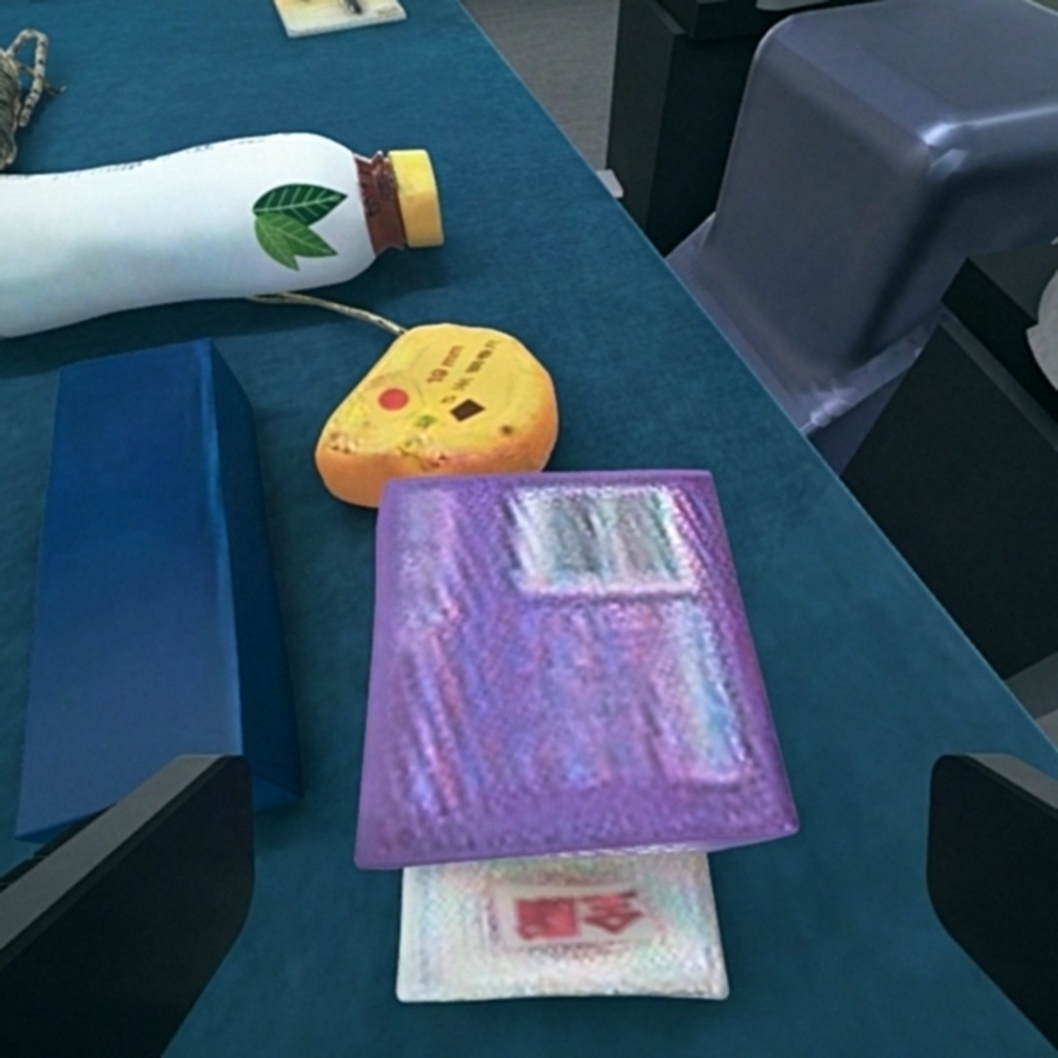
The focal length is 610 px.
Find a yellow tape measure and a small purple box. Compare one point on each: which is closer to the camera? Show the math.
Yellow tape measure: pixel (386, 426), depth ≈ 19.9 cm
Small purple box: pixel (514, 728), depth ≈ 9.7 cm
Comparison: 9.7 < 19.9
Closer to the camera: small purple box
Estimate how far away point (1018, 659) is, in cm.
27.3
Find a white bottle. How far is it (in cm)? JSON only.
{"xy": [113, 259], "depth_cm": 24.9}
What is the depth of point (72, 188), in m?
0.242
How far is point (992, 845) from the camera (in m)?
0.066
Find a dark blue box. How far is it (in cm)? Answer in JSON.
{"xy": [183, 586], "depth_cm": 16.6}
